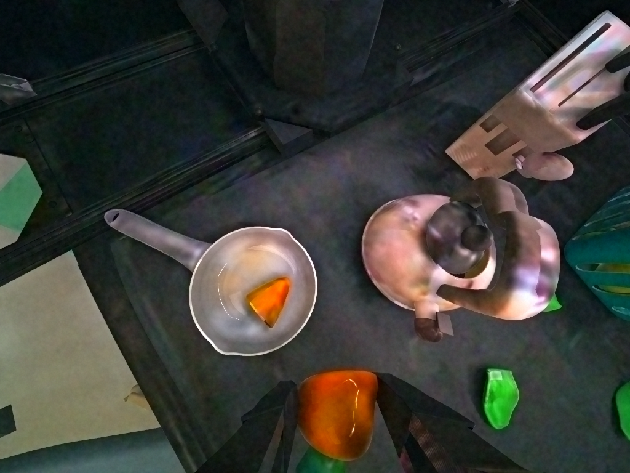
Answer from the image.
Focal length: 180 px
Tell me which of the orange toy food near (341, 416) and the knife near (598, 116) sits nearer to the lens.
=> The orange toy food
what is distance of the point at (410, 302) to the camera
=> 17 centimetres
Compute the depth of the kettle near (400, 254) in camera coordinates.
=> 16 centimetres
